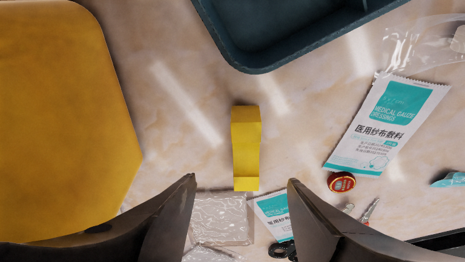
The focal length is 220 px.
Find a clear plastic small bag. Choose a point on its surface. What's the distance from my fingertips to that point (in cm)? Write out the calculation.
Where the fingertips would meet: pixel (240, 172), depth ≈ 14.0 cm
Clear plastic small bag: pixel (430, 34), depth ≈ 13.3 cm
Forward = object depth - fingertip depth = 13.3 - 14.0 = -0.7 cm
Right of the fingertips ≈ 11.7 cm
Down from the fingertips ≈ -8.6 cm
Total distance = √(forward² + right² + down²) = √((-0.7)² + 11.7² + (-8.6)²) = 14.5 cm
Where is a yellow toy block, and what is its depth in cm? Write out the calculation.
Location: (244, 157)
Opposite edges: (232, 148), (259, 148)
Size in pixels = 259 - 232 = 27 px
Real size ≈ 2.3 cm
Depth = focal length · real size / size in pixels = 220 · 2.3 / 27 = 18.7 cm
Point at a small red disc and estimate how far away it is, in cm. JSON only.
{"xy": [334, 184], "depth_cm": 21.9}
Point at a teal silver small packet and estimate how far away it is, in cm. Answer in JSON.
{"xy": [451, 178], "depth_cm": 20.4}
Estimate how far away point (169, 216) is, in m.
0.099
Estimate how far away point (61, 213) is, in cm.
11.1
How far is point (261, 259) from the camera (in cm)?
33.0
